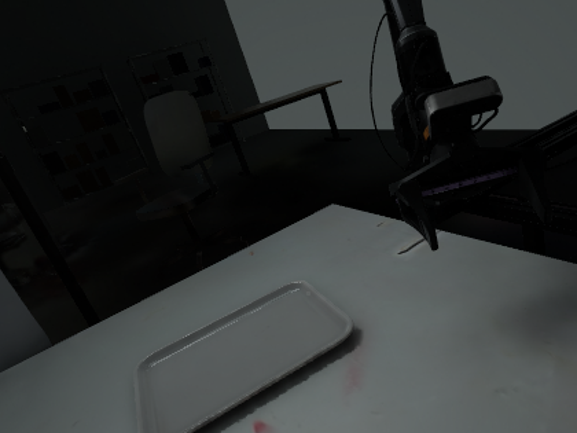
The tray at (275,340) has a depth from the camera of 0.548m.
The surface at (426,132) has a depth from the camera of 0.490m.
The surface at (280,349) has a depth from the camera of 0.524m.
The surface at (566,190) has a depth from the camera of 0.670m.
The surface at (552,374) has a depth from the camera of 0.349m.
